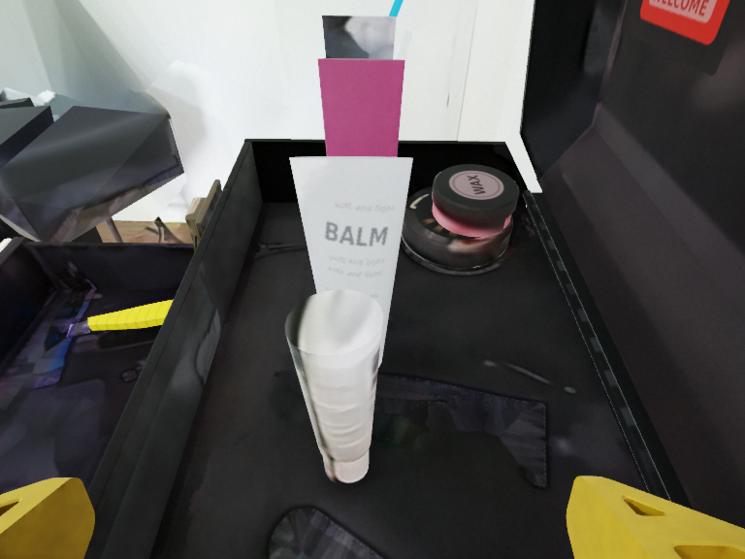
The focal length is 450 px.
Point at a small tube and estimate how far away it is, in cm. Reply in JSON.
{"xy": [328, 333], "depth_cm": 14.5}
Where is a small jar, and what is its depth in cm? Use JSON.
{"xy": [467, 198], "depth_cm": 31.6}
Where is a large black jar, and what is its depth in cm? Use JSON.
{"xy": [438, 245], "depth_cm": 32.1}
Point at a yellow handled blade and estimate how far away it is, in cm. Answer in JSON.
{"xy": [144, 312], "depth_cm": 37.8}
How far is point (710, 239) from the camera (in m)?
0.219
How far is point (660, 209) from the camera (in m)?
0.260
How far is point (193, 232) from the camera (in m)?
0.299
